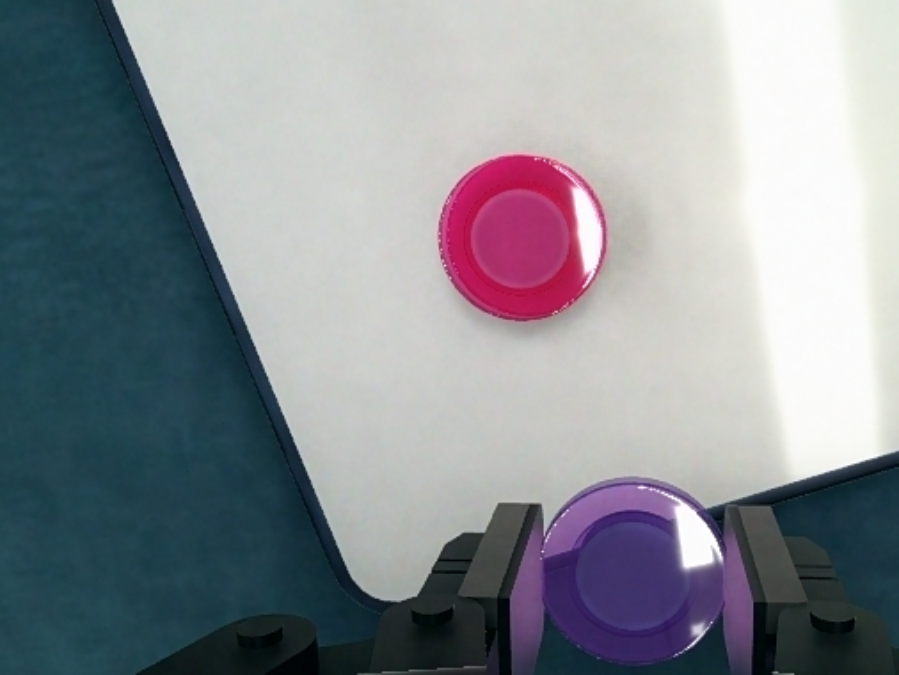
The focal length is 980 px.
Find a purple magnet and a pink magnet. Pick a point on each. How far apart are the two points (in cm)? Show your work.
Purple magnet: at (658, 539), depth: about 15.2 cm
Pink magnet: at (530, 253), depth: about 17.7 cm
Difference in the image plane: about 5.1 cm
Depth difference = 17.7 - 15.2 = 2.5 cm
Distance = sqrt(difference in the image plane^2 + depth difference^2) = sqrt(5.1^2 + 2.5^2) = 5.7 cm
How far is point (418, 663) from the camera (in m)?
0.10
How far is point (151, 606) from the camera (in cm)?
21.8
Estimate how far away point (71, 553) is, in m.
0.22
